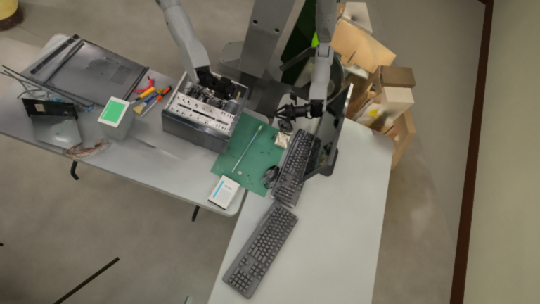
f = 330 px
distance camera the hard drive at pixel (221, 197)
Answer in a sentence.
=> That's 1.59 metres.
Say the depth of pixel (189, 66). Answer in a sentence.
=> I'd say 1.39 metres.
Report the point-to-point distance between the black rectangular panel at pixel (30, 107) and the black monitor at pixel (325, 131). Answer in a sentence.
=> The distance is about 1.42 metres.
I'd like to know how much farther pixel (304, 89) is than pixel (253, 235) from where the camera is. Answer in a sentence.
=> I'd say 0.80 metres.
